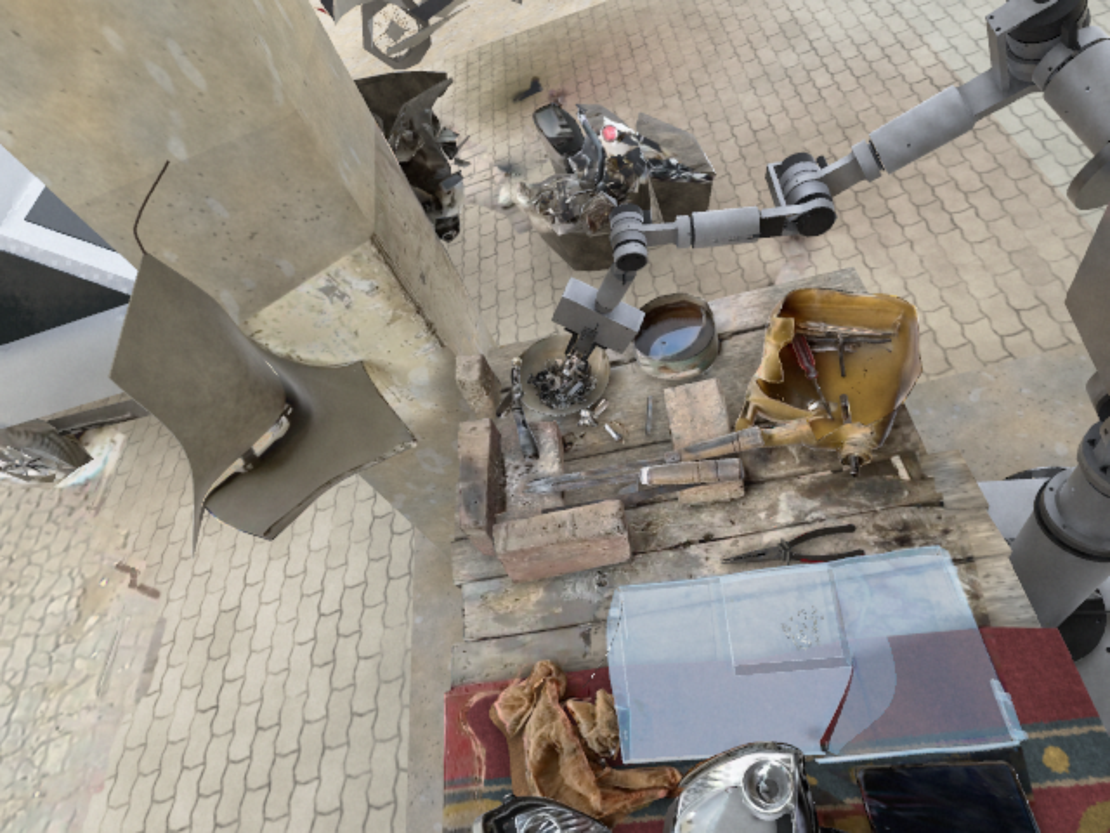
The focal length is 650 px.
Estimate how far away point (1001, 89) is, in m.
0.86
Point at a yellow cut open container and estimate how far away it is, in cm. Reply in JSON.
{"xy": [887, 372], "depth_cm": 110.3}
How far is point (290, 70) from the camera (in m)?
0.95
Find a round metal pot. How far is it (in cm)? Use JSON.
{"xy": [682, 354], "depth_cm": 120.9}
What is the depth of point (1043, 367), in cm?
185.4
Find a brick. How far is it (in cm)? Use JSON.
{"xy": [509, 498], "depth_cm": 111.7}
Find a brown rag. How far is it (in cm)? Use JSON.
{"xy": [574, 776], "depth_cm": 85.3}
